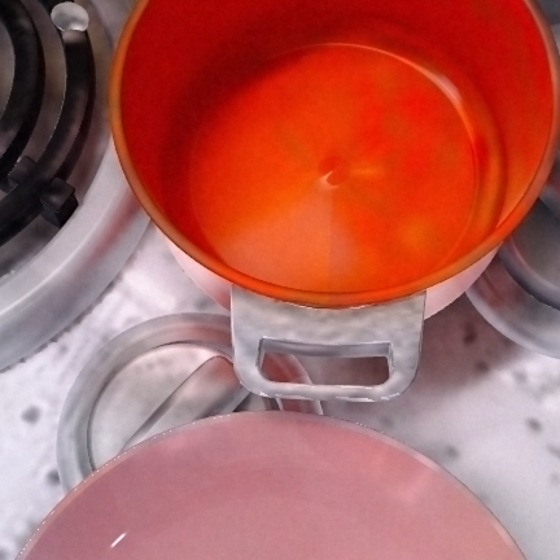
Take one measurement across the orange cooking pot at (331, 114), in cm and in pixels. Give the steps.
Real size ≈ 7.1 cm
Edge pixels: (137, 200), (535, 200)
Size in pixels = 535 - 137 = 398 px
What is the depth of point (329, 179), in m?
0.224
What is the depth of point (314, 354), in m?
0.181
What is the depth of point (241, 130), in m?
0.228
